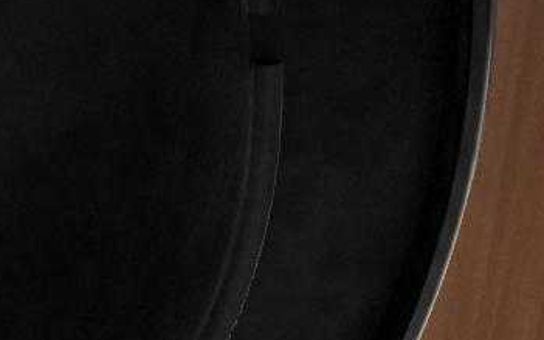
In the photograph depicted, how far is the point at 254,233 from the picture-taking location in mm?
104

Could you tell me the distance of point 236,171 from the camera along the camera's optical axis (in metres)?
0.136

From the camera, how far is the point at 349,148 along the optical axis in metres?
0.100

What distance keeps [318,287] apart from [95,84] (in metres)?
0.090

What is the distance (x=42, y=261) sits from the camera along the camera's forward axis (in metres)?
0.177

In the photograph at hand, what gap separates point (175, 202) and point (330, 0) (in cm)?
7.0

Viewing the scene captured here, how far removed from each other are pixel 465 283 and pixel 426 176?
0.615ft

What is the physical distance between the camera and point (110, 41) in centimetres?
18.5

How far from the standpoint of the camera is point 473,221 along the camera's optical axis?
0.900ft

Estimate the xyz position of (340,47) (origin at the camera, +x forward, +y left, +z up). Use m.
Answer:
(0.095, -0.006, 0.011)

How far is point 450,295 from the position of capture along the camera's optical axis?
0.287 meters

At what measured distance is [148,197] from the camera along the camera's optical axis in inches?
6.49

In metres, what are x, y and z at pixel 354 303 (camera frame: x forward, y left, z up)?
(0.110, -0.009, -0.014)

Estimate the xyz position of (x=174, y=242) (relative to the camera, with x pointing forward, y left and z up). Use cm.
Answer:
(15.0, 1.4, -1.0)

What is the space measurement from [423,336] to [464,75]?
0.208m

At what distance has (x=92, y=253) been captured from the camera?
0.169m
